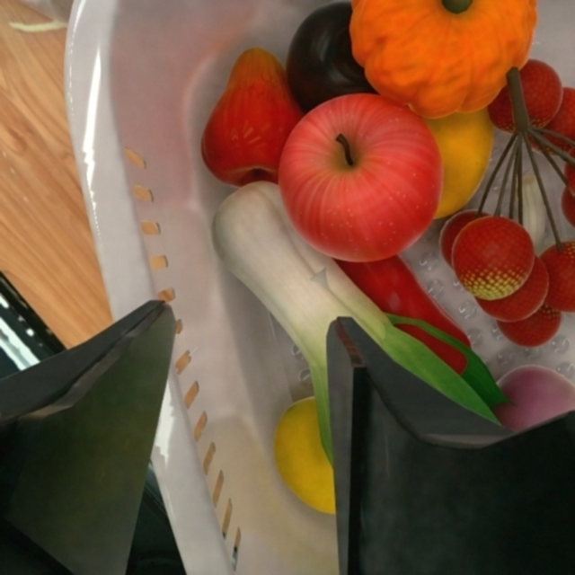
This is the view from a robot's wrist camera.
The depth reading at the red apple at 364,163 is 0.236 metres.
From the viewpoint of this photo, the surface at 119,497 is 0.108 metres away.
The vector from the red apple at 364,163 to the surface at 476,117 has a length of 0.083 metres.
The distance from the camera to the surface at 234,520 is 0.225 metres.
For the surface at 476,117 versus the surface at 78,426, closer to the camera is the surface at 78,426.
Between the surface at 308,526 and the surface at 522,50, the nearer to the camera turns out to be the surface at 522,50.
